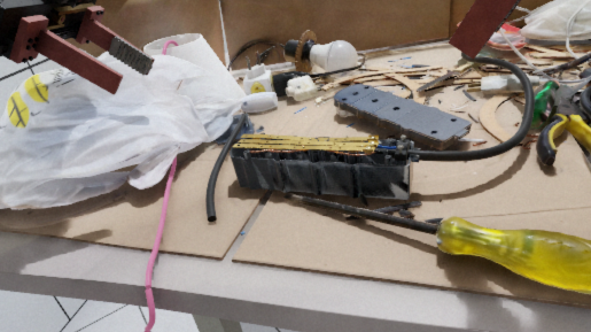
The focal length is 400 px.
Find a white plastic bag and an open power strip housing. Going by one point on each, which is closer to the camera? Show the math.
White plastic bag: pixel (35, 138), depth ≈ 41.7 cm
Open power strip housing: pixel (372, 170), depth ≈ 34.2 cm
Depths: 34.2 < 41.7
Closer: open power strip housing
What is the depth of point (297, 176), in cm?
37.2
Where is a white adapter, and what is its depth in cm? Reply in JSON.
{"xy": [251, 82], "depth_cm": 57.4}
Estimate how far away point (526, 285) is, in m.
0.255
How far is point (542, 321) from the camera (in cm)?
23.7
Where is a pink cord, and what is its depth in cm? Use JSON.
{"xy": [163, 221], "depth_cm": 36.0}
